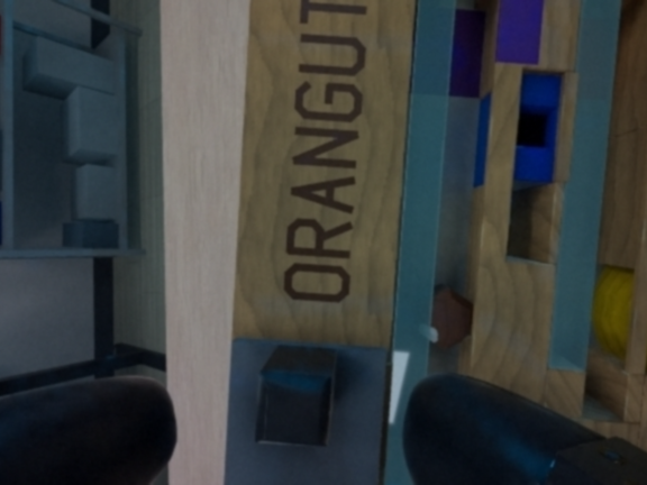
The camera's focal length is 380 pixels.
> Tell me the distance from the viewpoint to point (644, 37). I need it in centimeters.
9.4
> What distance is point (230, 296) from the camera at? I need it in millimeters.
404
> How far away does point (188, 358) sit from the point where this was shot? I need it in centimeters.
46.1
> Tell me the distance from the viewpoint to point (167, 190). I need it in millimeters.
498
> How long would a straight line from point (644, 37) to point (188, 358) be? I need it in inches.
18.9
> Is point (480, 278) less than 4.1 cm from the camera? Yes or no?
No
